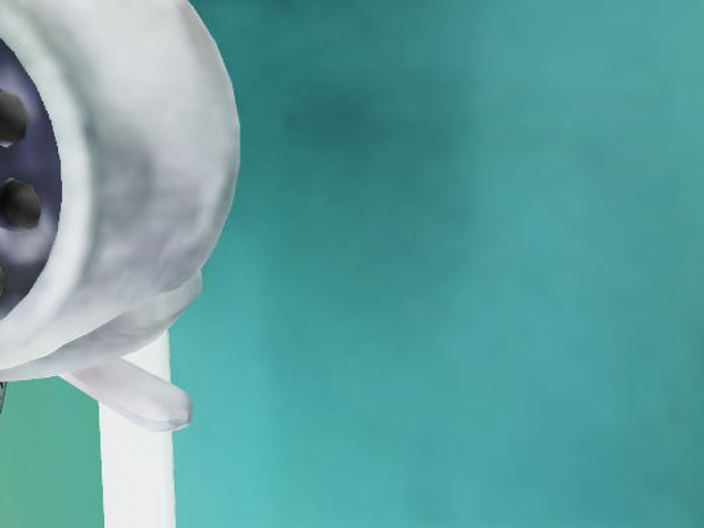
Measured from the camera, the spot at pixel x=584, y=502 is 0.215 m away.
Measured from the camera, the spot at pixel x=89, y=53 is 0.113 m away.
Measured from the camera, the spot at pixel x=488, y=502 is 0.231 m away.
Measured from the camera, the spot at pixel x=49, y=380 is 0.350 m away.
